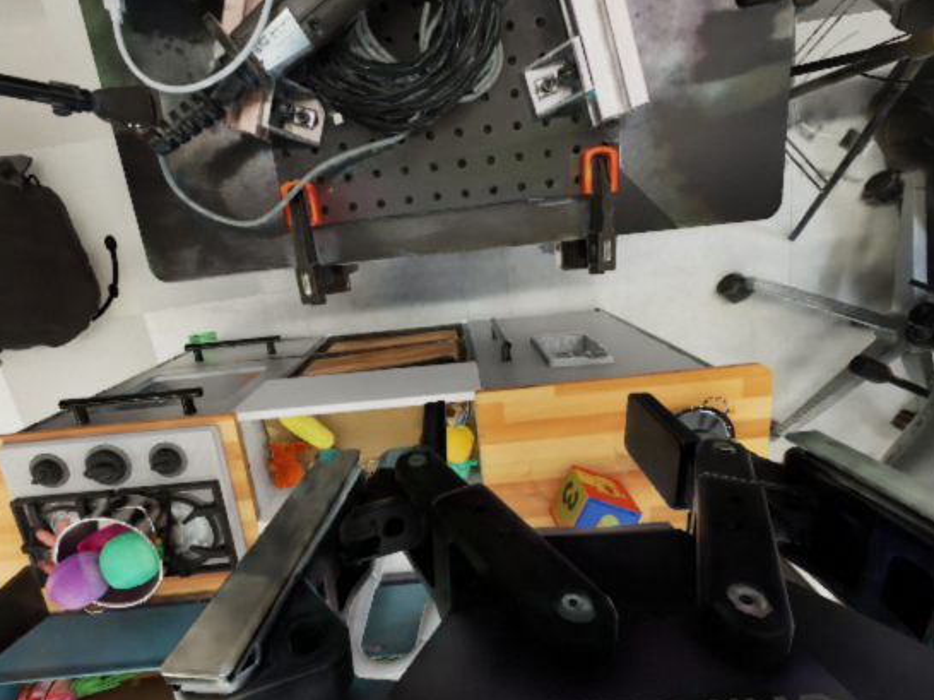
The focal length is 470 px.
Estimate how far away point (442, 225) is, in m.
0.444
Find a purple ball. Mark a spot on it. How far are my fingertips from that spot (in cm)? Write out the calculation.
Where the fingertips would meet: pixel (534, 412), depth ≈ 17.0 cm
Purple ball: pixel (79, 574), depth ≈ 54.6 cm
Ahead = object depth - fingertip depth = 54.6 - 17.0 = 37.6 cm
Right of the fingertips ≈ -46.0 cm
Down from the fingertips ≈ 23.6 cm
Distance = √(ahead² + right² + down²) = √(37.6² + (-46.0)² + 23.6²) = 63.9 cm
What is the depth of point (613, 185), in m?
0.415
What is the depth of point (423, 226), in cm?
44.4
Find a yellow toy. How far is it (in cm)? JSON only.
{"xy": [315, 437], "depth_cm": 69.7}
